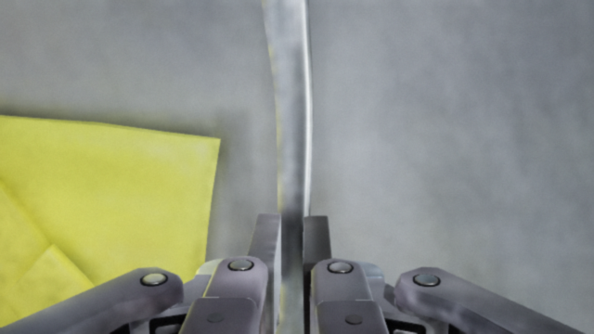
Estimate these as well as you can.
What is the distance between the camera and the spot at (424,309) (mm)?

123 millimeters.

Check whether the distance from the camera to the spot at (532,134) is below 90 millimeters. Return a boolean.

False

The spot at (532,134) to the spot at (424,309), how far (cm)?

11.0 centimeters.

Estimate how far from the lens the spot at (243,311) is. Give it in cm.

10.8 centimeters.

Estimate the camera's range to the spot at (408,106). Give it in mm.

210 millimeters.

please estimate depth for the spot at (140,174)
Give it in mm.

216 millimeters.

